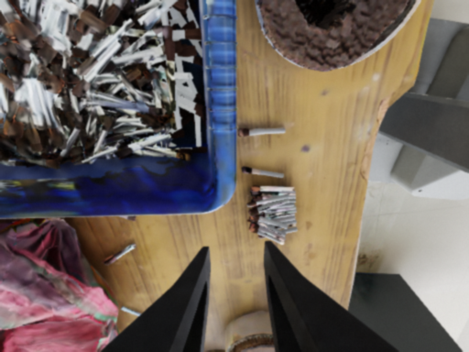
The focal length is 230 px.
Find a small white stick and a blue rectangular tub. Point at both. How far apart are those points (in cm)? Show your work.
Small white stick: at (248, 171), depth ≈ 18.6 cm
Blue rectangular tub: at (175, 195), depth ≈ 12.0 cm
Gap across the image ≈ 4.5 cm
Depth gap = 18.6 − 12.0 = 6.6 cm
Straight-line distance = √(gap across the image² + depth gap²) = √(4.5² + 6.6²) = 8.0 cm
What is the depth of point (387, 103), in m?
0.169
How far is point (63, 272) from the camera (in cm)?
19.0
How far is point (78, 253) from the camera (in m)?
0.206
